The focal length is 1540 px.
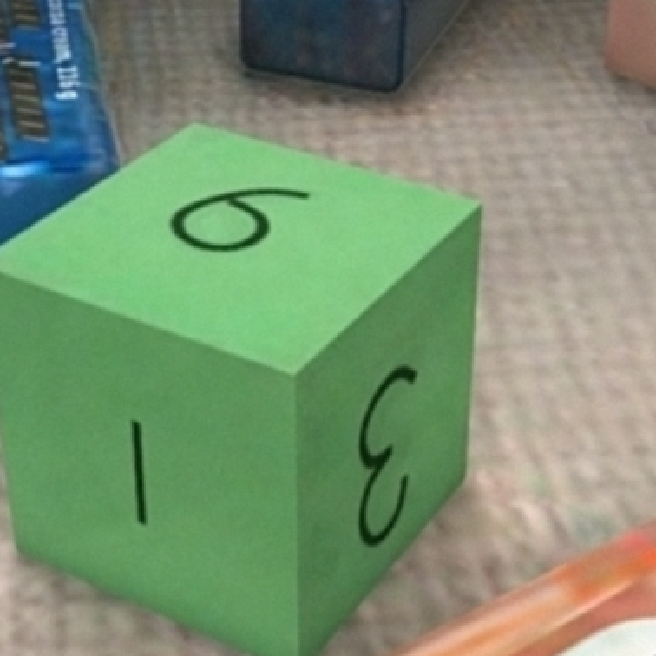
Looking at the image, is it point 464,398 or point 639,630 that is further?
point 464,398

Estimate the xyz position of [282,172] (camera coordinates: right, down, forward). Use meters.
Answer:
(-0.009, -0.031, 0.310)

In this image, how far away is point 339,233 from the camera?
0.948 ft

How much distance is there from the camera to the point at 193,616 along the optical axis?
0.30m

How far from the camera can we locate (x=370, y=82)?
1.645ft

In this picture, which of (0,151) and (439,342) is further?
(0,151)

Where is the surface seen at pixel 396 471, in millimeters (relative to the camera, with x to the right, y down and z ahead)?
(13, 28, 300)

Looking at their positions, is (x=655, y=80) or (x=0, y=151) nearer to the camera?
(x=0, y=151)

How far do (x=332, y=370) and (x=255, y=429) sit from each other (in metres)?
0.02

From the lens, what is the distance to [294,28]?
502mm

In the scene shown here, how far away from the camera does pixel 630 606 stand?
0.781 feet

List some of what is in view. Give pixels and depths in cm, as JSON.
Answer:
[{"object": "green numbered cube", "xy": [287, 424], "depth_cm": 25.7}]

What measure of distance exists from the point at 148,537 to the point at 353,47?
0.25 metres

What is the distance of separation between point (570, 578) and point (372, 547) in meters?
0.07

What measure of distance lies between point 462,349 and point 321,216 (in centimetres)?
4.2

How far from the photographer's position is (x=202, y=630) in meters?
0.30

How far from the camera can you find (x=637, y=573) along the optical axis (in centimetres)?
24.4

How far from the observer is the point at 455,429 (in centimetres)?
32.2
